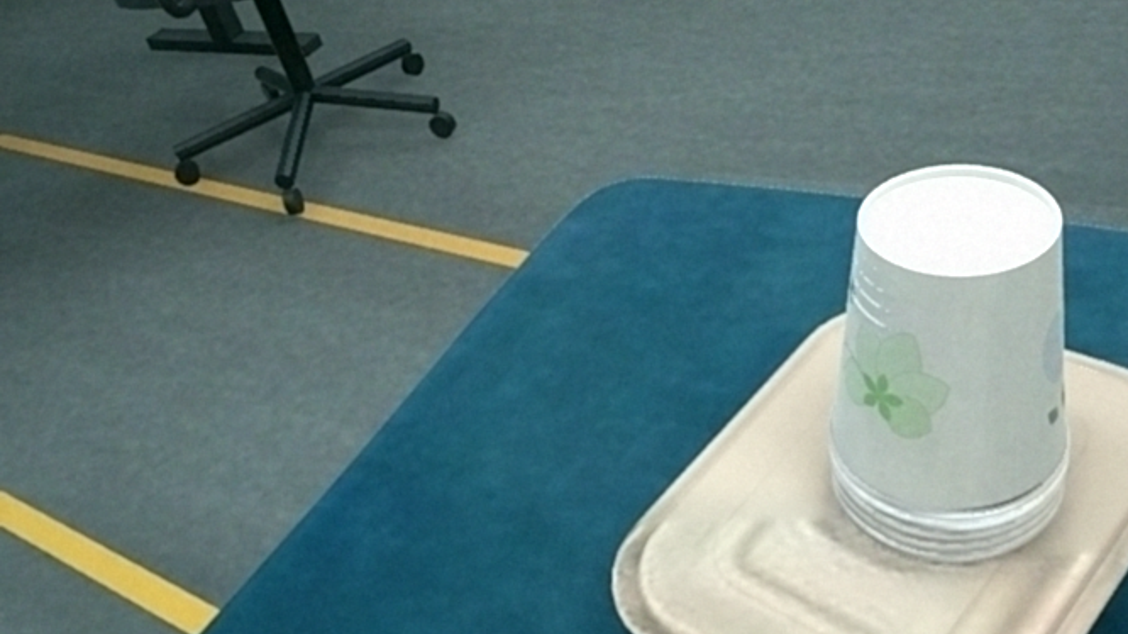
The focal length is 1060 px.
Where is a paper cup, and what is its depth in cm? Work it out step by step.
Position in the image: (905, 395)
Endpoints: (949, 166), (949, 520)
Span in pixels = 520 - 166 = 354 px
Actual span ≈ 9.9 cm
Depth = focal length × actual span / span in pixels = 1060 × 9.9 / 354 = 29.6 cm
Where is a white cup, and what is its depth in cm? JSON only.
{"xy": [920, 555], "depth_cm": 31.3}
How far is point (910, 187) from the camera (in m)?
0.294
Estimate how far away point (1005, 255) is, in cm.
26.5
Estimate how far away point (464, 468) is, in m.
0.453
